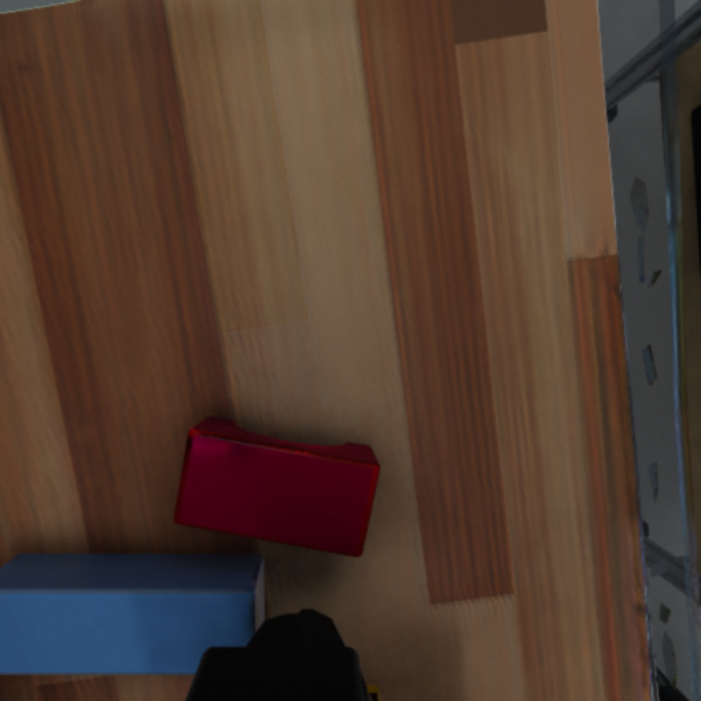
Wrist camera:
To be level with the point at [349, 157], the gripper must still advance 4 cm.
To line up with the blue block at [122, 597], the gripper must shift left.
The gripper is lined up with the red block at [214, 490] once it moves 3 cm left and 5 cm up.
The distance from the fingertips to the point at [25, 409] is 12 cm.
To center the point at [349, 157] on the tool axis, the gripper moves 2 cm right and 15 cm up.
